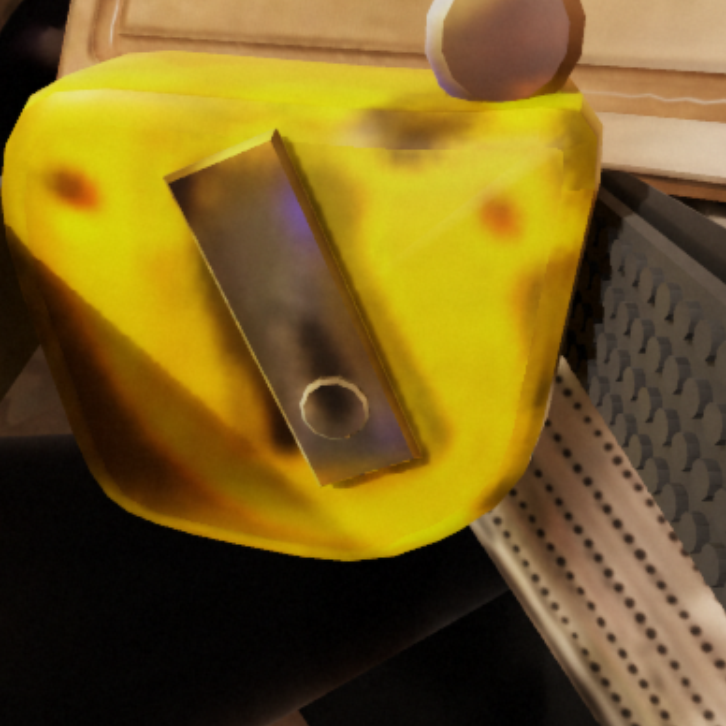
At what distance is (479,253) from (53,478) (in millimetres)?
262

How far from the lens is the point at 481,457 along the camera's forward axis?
0.299 ft

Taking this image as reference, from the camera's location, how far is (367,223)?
8.1cm

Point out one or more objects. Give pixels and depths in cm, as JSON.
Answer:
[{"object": "yellow tape measure", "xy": [403, 354], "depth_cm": 8.7}]

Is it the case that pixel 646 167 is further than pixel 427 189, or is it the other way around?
pixel 646 167

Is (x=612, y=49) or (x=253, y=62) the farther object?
(x=612, y=49)

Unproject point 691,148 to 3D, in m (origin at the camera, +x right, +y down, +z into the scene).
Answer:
(0.070, -0.045, 0.188)

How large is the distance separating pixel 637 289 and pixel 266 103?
1.49 inches

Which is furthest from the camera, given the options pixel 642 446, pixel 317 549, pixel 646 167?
pixel 646 167

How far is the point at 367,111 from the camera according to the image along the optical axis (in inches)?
3.09

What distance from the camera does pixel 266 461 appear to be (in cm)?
9.4

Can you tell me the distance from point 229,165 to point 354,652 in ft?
1.314

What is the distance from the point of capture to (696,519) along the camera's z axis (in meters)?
0.067

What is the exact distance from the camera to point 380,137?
7.8 centimetres

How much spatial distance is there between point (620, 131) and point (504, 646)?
1.965 ft

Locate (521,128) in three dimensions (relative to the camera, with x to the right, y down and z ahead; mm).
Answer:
(14, -20, 77)

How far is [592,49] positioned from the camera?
19.9cm

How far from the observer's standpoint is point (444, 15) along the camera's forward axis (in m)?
0.076
